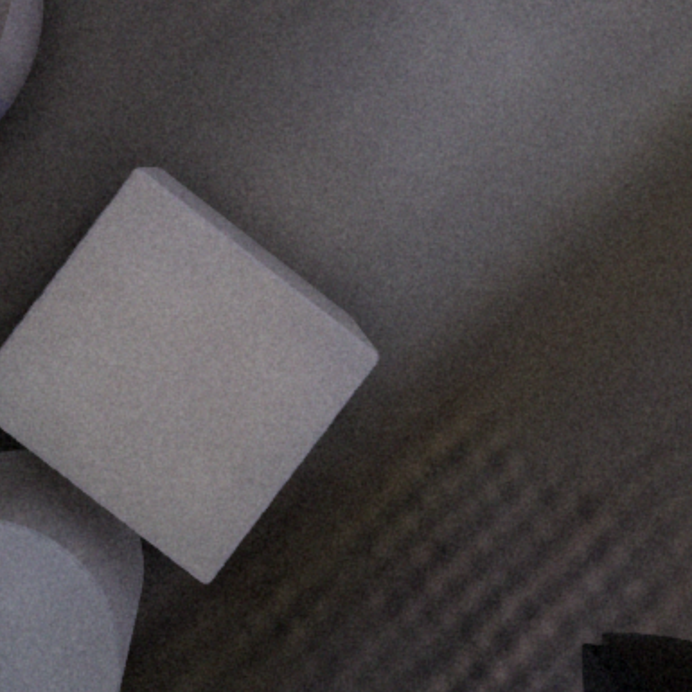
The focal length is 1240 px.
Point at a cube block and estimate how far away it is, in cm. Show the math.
Position in the image: (160, 302)
Edge pixels: (52, 277), (299, 465)
Size in pixels = sqrt((299 - 52)**2 + (465 - 277)**2) = 310 px
Real size ~ 3.0 cm
Depth = focal length * real size / size in pixels = 1240 * 3.0 / 310 = 12.0 cm
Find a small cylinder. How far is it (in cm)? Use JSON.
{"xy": [20, 669], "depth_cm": 12.1}
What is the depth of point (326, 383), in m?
0.119
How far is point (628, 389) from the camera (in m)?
0.149
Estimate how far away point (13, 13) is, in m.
0.141
